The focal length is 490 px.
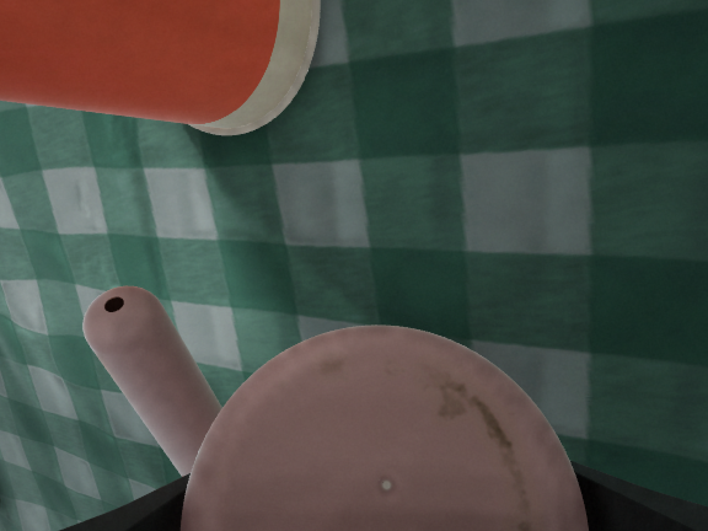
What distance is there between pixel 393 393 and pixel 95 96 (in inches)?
4.21

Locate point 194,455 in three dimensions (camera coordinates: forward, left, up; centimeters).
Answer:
(14.7, 4.8, -5.8)

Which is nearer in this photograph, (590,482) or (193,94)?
(590,482)

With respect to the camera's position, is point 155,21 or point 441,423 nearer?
point 441,423

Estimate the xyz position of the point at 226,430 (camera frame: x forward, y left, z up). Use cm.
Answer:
(8.7, 2.3, -3.0)

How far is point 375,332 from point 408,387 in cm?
1.4

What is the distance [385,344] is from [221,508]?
4.1 centimetres

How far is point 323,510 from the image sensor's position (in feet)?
0.257

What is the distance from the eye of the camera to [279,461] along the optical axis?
0.083 meters

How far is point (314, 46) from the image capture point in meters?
0.164

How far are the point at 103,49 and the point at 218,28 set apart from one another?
0.106 ft

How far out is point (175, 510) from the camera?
0.277 feet

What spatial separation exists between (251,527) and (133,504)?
0.82 inches

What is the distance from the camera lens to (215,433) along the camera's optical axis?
0.288 feet

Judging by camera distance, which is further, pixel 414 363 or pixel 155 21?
pixel 155 21

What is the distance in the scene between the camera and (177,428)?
5.22 inches

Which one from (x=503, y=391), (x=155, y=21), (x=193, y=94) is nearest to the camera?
(x=503, y=391)

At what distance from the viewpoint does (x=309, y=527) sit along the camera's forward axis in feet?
0.252

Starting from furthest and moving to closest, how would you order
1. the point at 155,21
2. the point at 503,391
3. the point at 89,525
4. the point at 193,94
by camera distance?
the point at 193,94, the point at 155,21, the point at 503,391, the point at 89,525

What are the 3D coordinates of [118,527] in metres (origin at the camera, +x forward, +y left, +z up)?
(0.070, 0.034, -0.038)

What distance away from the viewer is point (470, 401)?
9.0cm

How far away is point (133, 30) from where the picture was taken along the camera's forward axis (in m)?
0.116
